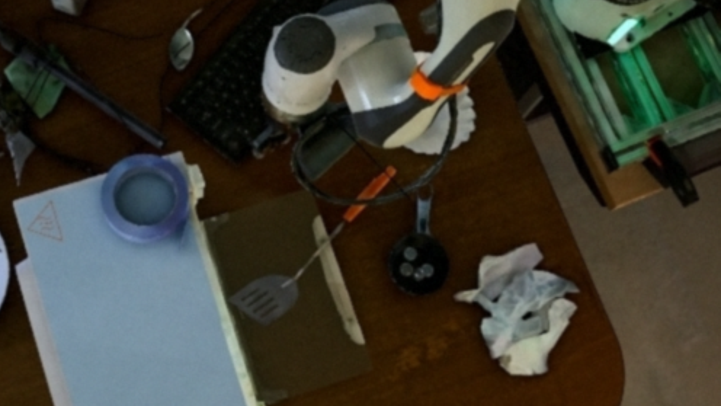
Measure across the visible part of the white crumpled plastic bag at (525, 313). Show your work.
Actual size ≈ 15.3 cm
Endpoints: (479, 267), (555, 342)
Apparent size = √((555 - 479)² + (342 - 267)²) = 107 px
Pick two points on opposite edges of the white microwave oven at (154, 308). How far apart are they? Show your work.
Actual size ≈ 43.7 cm
Endpoints: (37, 347), (332, 251)
Apparent size = √((332 - 37)² + (347 - 251)²) = 310 px
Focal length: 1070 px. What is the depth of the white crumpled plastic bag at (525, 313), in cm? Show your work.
Depth = focal length × actual size / apparent size = 1070 × 15.3 / 107 = 153.0 cm
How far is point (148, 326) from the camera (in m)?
1.309
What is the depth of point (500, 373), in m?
1.520
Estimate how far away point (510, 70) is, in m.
1.839
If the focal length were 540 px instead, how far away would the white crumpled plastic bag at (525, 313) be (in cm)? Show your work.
Depth = focal length × actual size / apparent size = 540 × 15.3 / 107 = 77.2 cm
